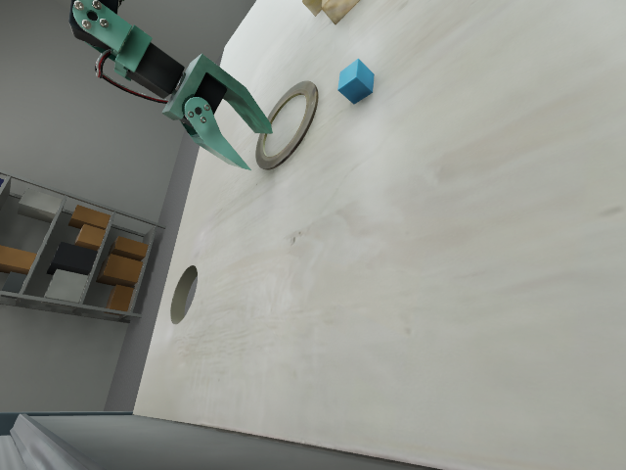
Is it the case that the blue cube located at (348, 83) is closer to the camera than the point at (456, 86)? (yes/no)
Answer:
No.
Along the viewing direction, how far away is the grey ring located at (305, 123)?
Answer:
11.9 inches.
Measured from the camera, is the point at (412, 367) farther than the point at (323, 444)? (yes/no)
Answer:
No.
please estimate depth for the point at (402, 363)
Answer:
6.0 inches.
